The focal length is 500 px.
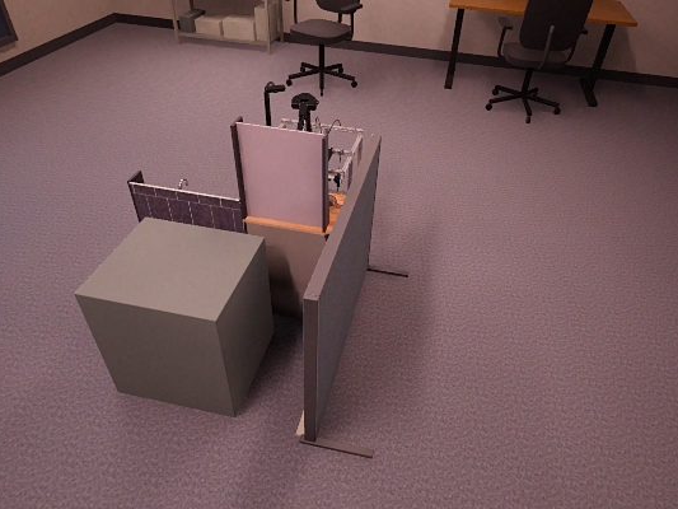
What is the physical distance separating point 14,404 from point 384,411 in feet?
4.74

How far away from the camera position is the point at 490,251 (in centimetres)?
277.6

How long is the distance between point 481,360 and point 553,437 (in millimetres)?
422

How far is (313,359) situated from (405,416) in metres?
0.63

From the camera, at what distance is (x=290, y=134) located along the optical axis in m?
1.79

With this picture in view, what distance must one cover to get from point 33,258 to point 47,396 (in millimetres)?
932

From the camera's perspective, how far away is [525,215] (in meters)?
3.05

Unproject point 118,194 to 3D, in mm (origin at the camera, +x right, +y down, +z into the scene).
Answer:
(-1352, -373, 3132)

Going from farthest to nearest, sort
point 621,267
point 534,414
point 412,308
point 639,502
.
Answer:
point 621,267 > point 412,308 > point 534,414 > point 639,502

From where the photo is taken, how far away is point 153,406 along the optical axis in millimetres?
1995

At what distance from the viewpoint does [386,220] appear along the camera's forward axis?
2.98 m

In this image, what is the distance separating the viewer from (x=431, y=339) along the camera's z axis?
7.473ft

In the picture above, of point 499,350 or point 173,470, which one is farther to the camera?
point 499,350

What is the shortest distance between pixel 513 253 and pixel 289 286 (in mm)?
1318

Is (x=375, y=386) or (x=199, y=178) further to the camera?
(x=199, y=178)

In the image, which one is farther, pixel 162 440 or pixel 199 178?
pixel 199 178

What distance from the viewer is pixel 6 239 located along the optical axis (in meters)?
2.77

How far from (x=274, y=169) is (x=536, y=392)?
141.2 cm

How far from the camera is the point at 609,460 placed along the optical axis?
1.84 metres

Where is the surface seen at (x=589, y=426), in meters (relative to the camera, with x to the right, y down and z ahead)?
(0.998, 0.686, 1.941)

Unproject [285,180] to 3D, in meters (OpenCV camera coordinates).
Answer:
(-0.203, -0.285, 1.917)

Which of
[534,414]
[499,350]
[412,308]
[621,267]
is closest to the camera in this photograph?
[534,414]

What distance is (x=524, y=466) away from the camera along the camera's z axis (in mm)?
1815
